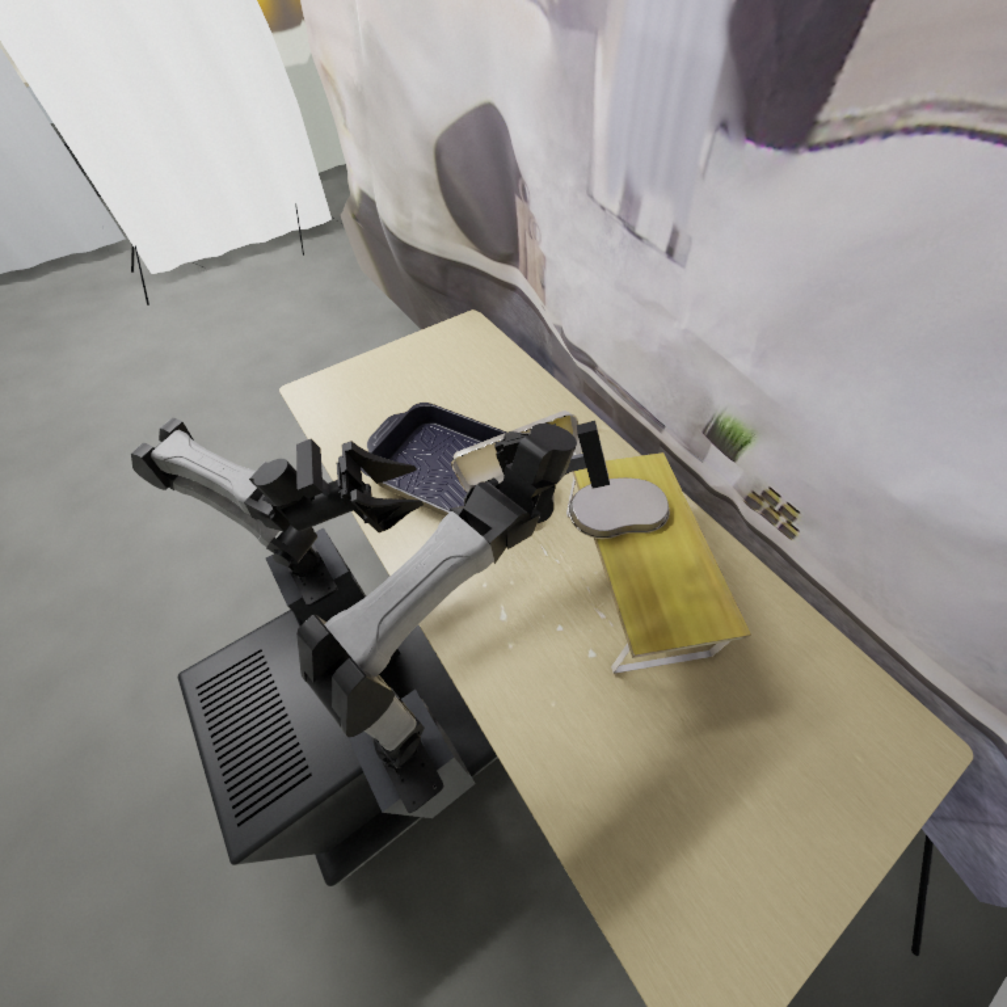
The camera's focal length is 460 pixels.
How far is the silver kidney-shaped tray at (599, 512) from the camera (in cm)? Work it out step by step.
True size ≈ 19.1 cm
Edges: (569, 514), (667, 500)
Size in pixels = √((667 - 569)² + (514 - 500)²) = 99 px
Depth = focal length × true size / size in pixels = 460 × 19.1 / 99 = 88.7 cm
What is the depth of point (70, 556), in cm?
190.1
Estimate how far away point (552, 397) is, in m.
1.33
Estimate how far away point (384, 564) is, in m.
1.03
